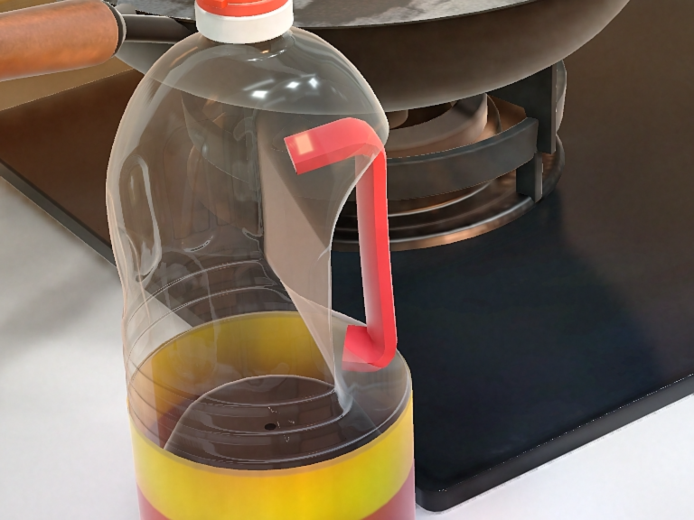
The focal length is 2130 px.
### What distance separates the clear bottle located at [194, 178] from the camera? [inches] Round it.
28in

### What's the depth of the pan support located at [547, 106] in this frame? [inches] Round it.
41in

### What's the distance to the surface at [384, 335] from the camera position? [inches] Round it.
31in

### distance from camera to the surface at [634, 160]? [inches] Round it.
44in

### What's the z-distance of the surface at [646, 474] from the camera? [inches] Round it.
36in

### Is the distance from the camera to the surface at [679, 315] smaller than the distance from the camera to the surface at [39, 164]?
Yes

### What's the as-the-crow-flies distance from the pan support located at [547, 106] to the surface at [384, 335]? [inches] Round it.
12in

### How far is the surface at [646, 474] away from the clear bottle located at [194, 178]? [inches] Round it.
11in

